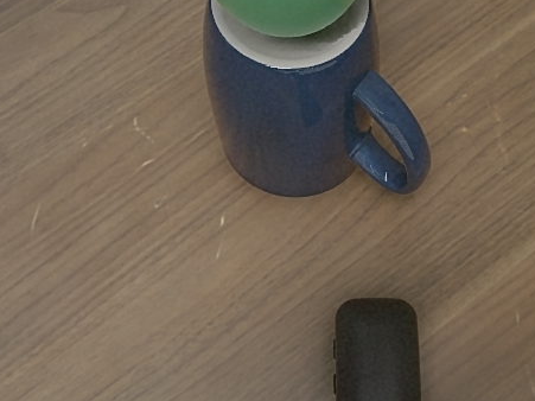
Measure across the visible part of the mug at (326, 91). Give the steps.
True size ~ 8.0 cm
Opposite edges: (210, 99), (391, 87)
Apparent size = sqrt((391 - 210)**2 + (99 - 87)**2) = 181 px
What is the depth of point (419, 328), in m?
0.313
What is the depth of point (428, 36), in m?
0.360
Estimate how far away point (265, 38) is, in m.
0.235
